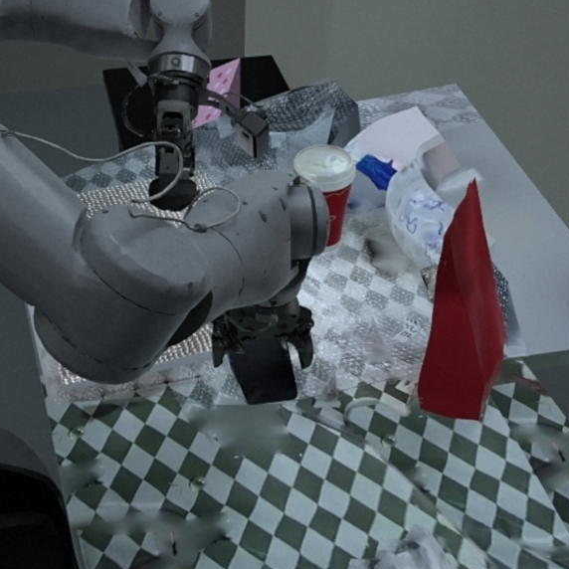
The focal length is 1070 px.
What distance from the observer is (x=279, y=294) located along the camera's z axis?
1.130 meters

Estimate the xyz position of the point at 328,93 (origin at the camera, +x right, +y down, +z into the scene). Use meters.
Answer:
(0.069, -0.299, 1.684)

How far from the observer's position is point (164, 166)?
129.9 cm

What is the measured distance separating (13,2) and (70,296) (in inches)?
30.43

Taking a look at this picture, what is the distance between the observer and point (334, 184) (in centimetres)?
141.6

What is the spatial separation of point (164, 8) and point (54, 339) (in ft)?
2.225

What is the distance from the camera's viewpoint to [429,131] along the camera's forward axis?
1.610 m

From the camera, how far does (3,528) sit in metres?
1.733

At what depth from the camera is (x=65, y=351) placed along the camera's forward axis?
30.99 inches

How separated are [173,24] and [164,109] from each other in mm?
113

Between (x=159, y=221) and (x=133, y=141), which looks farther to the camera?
(x=133, y=141)

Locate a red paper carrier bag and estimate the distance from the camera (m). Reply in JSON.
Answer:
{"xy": [457, 371], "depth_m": 1.227}

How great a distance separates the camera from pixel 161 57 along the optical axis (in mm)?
1348

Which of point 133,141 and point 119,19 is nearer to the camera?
point 119,19

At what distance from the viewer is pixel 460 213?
1133 millimetres

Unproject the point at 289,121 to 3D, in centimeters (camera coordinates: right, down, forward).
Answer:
(0.8, -24.8, 164.4)

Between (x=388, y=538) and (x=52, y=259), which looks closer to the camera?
(x=52, y=259)

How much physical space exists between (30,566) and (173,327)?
1.019m
